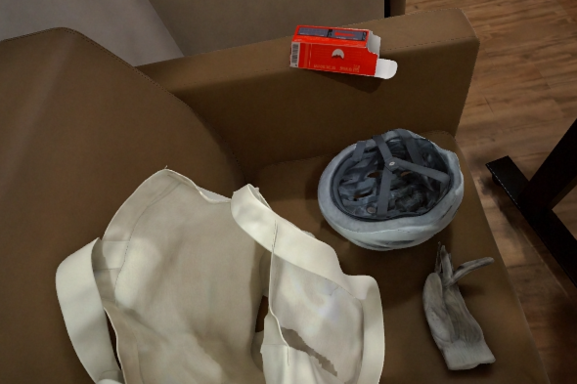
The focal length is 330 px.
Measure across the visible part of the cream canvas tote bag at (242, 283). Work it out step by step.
Actual size: about 34.1 cm
Edges: (55, 283), (377, 283)
Size in pixels = 377 - 55 = 322 px
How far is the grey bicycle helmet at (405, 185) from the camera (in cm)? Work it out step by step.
Actual size: about 24.6 cm
Edges: (322, 215), (459, 167)
Size in pixels = sqrt((459 - 322)^2 + (215 - 167)^2) = 145 px
Distance from the camera = focal length * actual size / size in pixels = 330 * 24.6 / 145 = 56.0 cm
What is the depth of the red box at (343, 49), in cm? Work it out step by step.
Actual size: about 15.0 cm
Edges: (291, 43), (379, 54)
Size in pixels = sqrt((379 - 291)^2 + (54 - 43)^2) = 89 px
Distance from the camera = focal length * actual size / size in pixels = 330 * 15.0 / 89 = 55.6 cm
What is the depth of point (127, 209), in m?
0.375
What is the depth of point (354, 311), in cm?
46.4
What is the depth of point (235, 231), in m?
0.545
